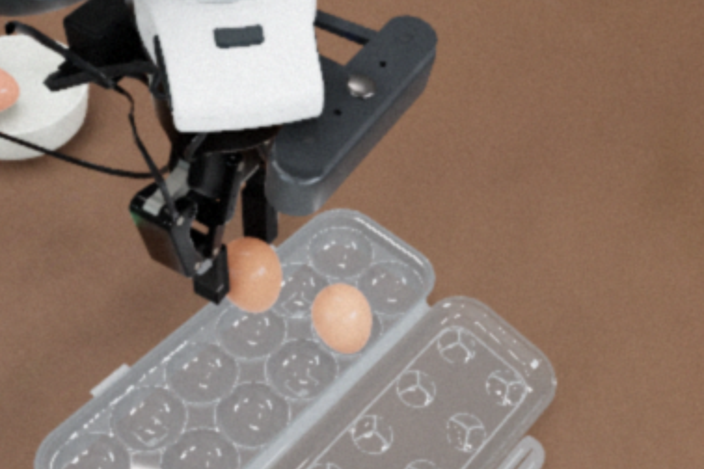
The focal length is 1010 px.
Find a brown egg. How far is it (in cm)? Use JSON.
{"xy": [248, 276], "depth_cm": 61.8}
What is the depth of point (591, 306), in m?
0.76
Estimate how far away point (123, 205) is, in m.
0.79
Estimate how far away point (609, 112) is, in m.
0.89
